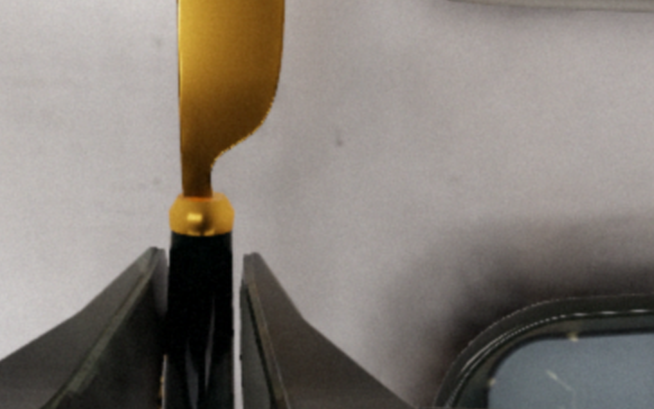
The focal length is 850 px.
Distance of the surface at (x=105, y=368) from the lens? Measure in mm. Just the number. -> 101
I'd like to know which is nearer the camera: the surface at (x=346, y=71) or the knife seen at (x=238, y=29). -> knife seen at (x=238, y=29)
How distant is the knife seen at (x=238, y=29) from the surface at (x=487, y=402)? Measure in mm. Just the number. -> 137
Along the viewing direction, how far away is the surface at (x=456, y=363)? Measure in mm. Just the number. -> 203
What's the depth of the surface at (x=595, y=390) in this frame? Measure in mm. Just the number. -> 233
